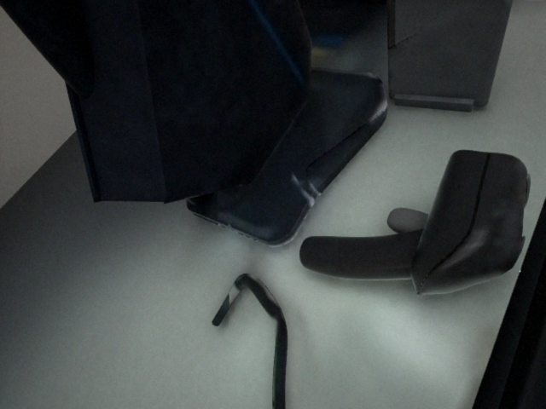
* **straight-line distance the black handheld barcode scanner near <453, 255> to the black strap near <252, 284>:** 0.15 m.
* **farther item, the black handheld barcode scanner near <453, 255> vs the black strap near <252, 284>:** The black strap.
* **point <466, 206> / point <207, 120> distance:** 0.16 m.
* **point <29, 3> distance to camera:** 0.15 m.
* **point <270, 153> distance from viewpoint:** 0.26 m.
